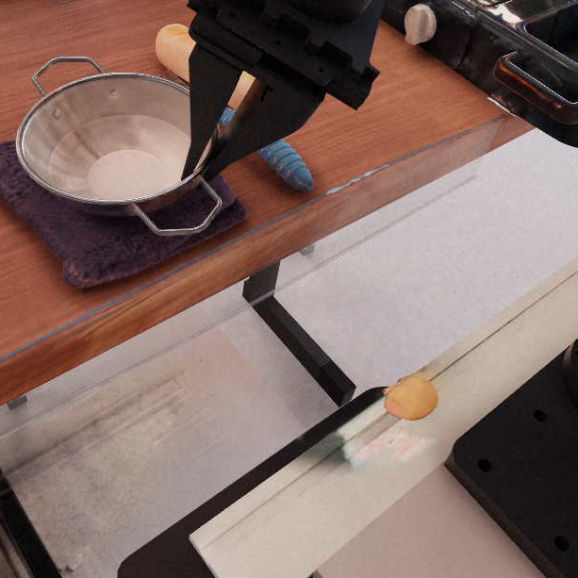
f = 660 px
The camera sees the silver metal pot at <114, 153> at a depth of 0.361 m.
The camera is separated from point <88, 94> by 0.355 m.
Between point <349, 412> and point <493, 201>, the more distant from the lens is point <493, 201>.
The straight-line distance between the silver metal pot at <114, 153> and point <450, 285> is 1.073 m.
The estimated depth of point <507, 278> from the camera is 1.381 m.
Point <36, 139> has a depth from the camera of 0.335 m.
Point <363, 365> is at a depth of 1.191 m.
